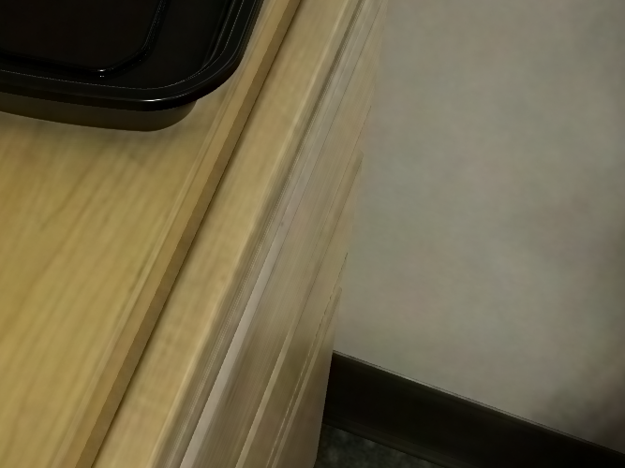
- Can you tell how far the surface at (548, 168) is from the camera, in cm? Round it. Answer in a sentence.
- I'd estimate 92 cm.
- The surface at (459, 288) vs the surface at (186, 344), which is nearer the lens? Answer in a sentence.
- That's the surface at (186, 344).
- How far is the surface at (333, 217) from where the picture was taken, in cm? Round it. Answer in a sentence.
- Its depth is about 80 cm.
